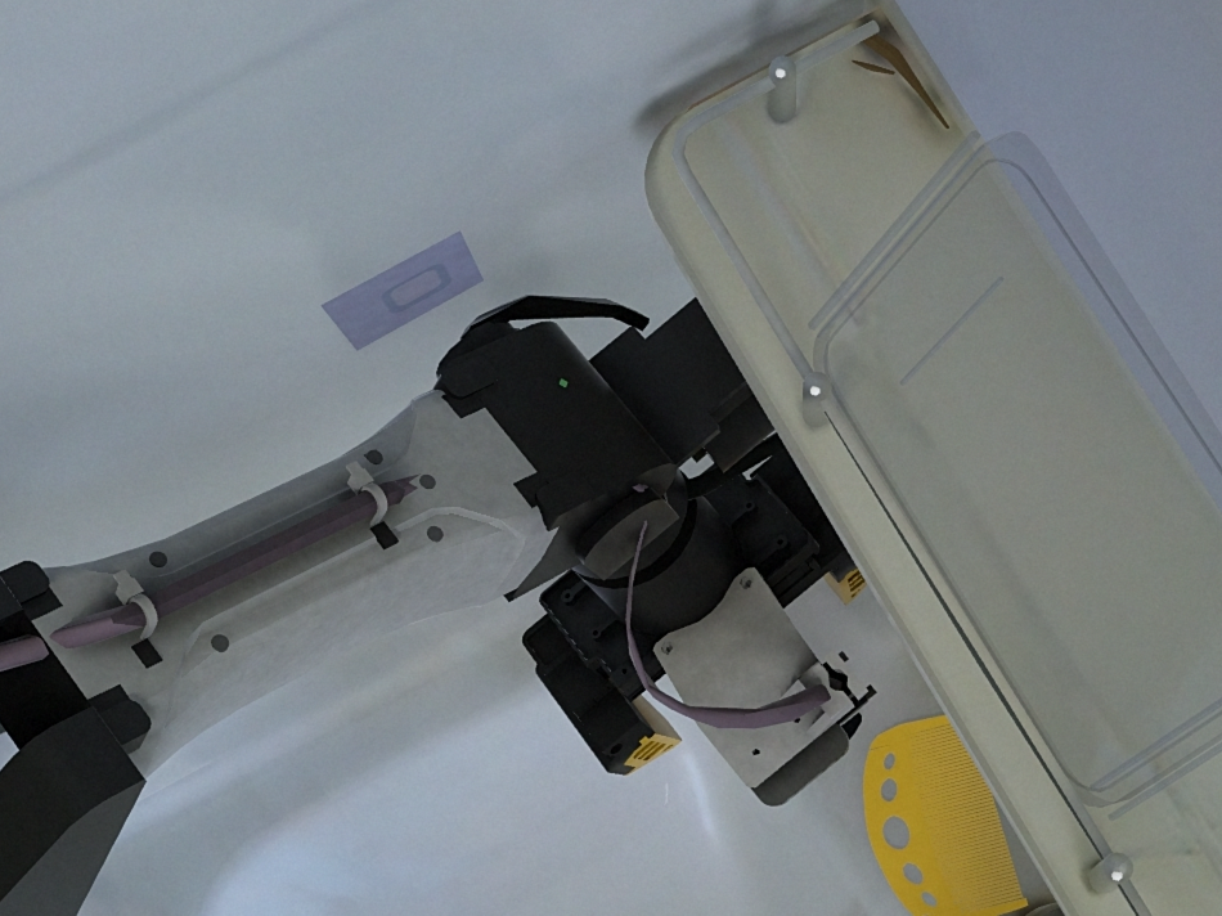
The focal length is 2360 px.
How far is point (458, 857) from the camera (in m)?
1.093
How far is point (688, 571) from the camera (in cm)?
90.1
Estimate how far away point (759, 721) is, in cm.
84.3
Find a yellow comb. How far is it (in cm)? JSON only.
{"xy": [908, 803], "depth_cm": 100.1}
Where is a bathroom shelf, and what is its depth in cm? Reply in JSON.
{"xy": [1045, 750], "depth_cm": 68.5}
